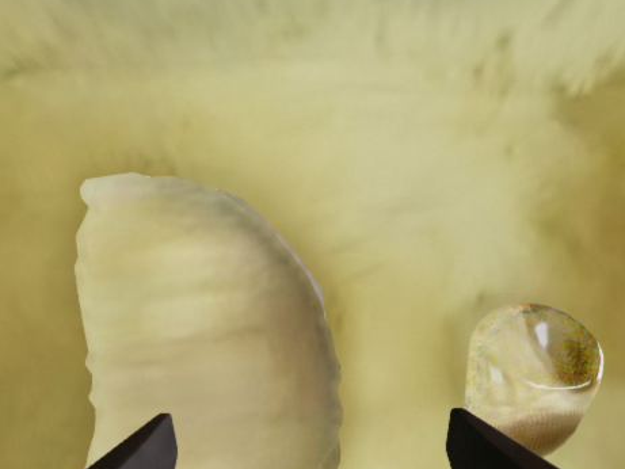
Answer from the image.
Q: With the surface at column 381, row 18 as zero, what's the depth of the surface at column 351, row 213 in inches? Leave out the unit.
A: 1.4
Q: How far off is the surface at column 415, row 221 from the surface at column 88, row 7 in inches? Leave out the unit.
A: 6.1
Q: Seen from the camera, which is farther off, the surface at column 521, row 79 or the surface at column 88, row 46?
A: surface at column 521, row 79
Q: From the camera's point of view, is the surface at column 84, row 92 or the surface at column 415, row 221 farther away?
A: surface at column 415, row 221
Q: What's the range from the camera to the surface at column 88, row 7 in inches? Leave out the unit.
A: 5.0
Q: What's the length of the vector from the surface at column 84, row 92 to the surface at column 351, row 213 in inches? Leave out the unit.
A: 4.8
